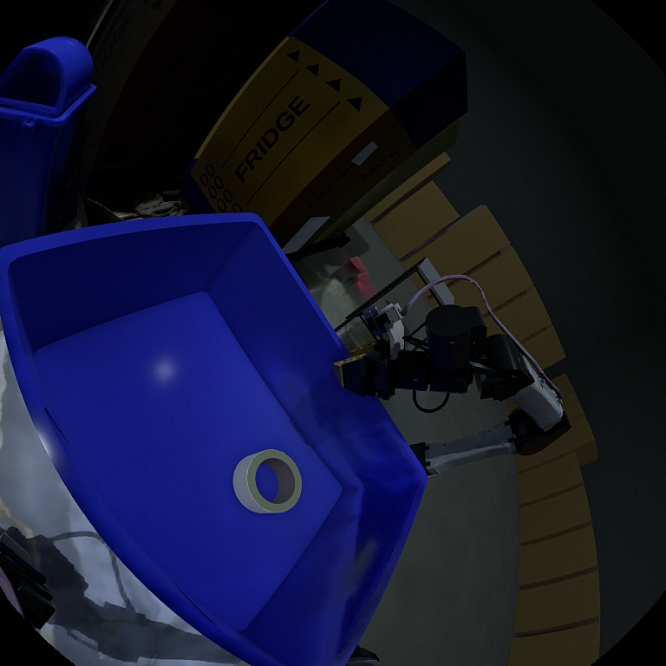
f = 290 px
> How far into the scene is the brown appliance carton at x=284, y=160, counting from the camera?
about 1.054 m
> Which is at a greater distance from the camera, the blue plastic crate at x=202, y=366 or the red grey container at x=350, y=267?
the red grey container
> Check: the surface at x=335, y=202 nearer than 2.1 m to camera?
yes
> Tell me the distance from the camera to the surface at x=236, y=127.
about 1.066 m
